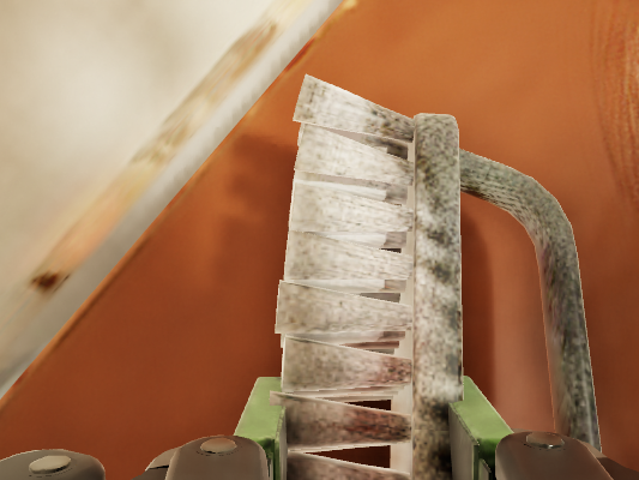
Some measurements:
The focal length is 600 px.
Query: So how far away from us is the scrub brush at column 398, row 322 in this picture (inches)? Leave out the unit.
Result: 4.2
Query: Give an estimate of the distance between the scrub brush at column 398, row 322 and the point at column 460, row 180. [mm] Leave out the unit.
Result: 42
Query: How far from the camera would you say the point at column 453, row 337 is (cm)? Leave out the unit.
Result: 10.5
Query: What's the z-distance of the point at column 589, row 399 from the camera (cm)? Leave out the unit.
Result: 11.3
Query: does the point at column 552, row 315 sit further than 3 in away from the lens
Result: Yes.
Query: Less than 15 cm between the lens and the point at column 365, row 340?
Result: Yes.
